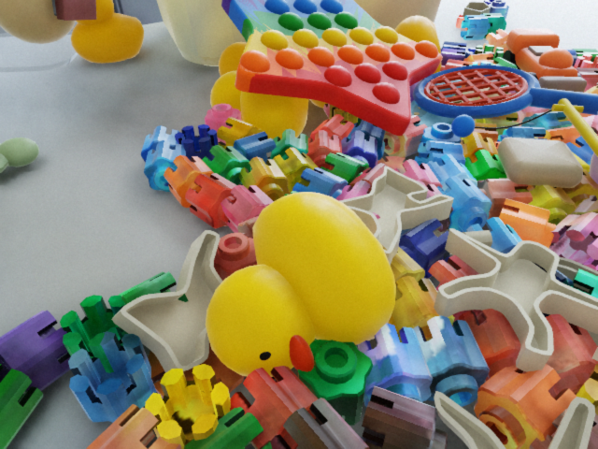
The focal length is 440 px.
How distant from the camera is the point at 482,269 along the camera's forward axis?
133mm

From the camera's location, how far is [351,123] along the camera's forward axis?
215 mm

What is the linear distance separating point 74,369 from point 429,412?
3.41 inches

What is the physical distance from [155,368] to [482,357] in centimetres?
8.9

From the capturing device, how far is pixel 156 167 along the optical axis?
189 mm

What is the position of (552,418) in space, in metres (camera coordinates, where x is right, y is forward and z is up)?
(0.058, 0.100, -0.044)

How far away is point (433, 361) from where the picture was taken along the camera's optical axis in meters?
0.113

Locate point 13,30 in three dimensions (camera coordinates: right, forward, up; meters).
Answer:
(-0.116, 0.180, 0.079)

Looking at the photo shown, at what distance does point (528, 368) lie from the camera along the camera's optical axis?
0.353 feet

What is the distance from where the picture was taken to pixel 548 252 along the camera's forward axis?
130mm

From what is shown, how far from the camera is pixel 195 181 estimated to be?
0.175m

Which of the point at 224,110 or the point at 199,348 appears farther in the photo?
the point at 224,110

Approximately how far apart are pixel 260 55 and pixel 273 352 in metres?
0.137

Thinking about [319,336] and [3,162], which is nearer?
[319,336]

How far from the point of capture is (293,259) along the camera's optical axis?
0.114m

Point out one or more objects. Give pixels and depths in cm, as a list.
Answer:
- yellow rubber duck (247, 324): 10.7 cm

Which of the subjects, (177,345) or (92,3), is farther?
(92,3)

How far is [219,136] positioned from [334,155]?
0.062 m
